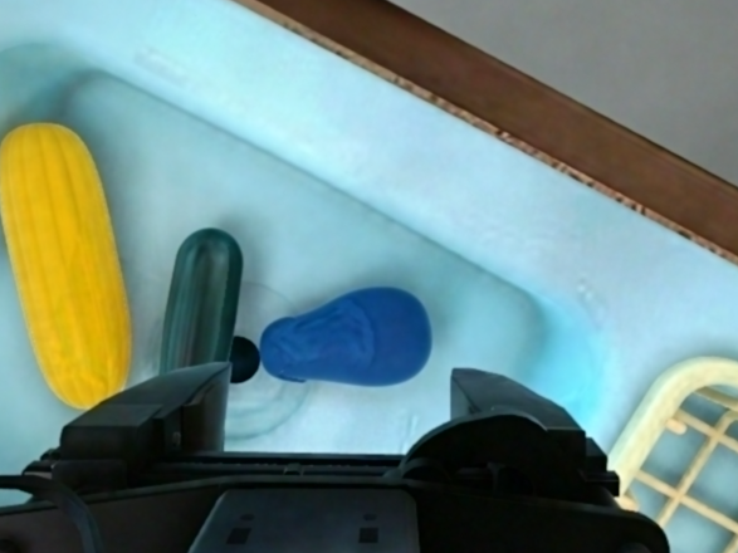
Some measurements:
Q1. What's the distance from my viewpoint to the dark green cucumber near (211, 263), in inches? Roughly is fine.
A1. 9

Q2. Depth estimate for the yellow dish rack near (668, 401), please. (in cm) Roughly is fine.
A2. 19

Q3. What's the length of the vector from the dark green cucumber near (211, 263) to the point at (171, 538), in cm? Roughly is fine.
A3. 14

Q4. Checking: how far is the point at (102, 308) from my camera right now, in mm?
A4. 238

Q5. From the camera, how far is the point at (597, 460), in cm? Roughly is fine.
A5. 12

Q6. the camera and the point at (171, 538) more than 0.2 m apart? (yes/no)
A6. No

